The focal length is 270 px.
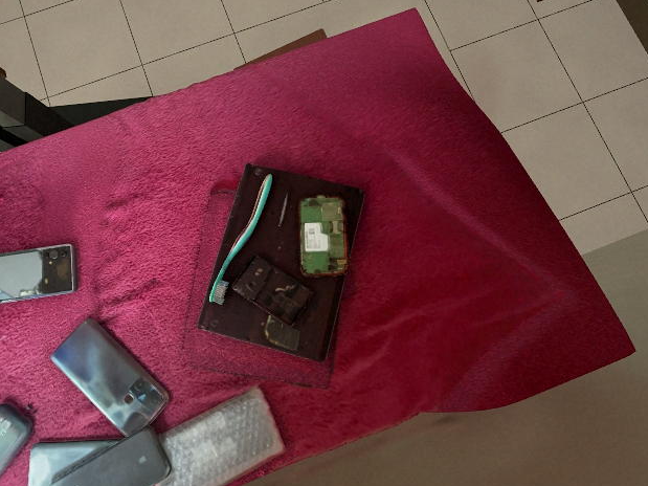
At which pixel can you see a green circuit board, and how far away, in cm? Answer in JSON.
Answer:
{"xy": [314, 255], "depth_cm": 36.2}

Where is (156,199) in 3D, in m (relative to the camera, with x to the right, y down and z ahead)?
(-0.251, -0.063, 0.409)

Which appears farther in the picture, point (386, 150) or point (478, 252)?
point (386, 150)

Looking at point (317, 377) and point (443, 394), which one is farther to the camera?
point (317, 377)

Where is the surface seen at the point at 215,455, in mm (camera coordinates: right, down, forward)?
(-143, 279, 332)

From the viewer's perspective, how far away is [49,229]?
39.9cm

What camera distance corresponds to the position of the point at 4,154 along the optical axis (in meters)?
0.425

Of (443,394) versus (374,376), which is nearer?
(443,394)

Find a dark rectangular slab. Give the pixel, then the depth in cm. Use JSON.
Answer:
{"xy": [233, 324], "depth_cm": 35.1}

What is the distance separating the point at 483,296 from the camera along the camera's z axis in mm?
335

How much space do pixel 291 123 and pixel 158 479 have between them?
530 mm

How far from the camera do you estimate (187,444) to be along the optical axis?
0.336m

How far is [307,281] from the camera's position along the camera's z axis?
363 millimetres

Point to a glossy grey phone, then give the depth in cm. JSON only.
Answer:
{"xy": [92, 355], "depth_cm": 35.8}

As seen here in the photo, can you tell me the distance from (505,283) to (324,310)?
223mm

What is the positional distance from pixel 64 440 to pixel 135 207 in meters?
0.336

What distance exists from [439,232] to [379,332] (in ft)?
0.518

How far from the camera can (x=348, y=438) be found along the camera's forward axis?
35.2cm

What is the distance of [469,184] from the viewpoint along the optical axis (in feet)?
1.147

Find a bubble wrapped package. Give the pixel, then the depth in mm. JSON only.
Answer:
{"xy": [218, 446], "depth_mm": 334}

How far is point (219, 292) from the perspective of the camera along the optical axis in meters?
0.345
